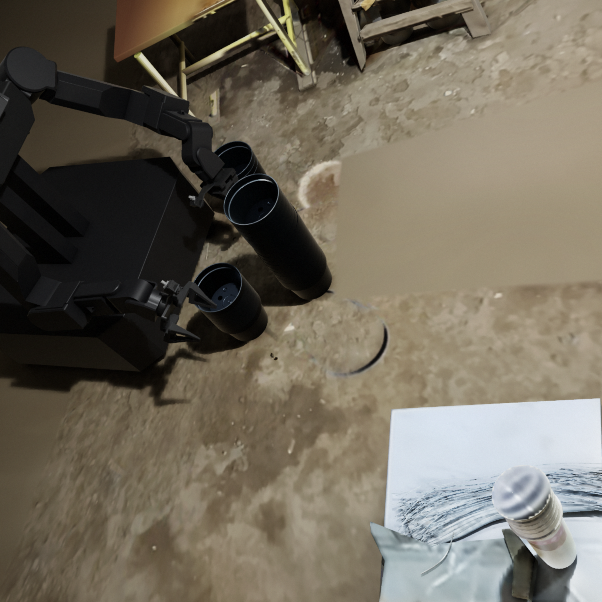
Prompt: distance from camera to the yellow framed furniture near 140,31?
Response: 256 cm

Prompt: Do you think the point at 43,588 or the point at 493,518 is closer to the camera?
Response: the point at 493,518

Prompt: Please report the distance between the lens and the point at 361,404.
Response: 200 cm

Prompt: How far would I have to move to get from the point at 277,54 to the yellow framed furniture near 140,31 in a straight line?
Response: 51 cm

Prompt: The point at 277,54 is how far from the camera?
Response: 285 cm

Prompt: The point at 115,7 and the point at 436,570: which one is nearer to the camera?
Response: the point at 436,570

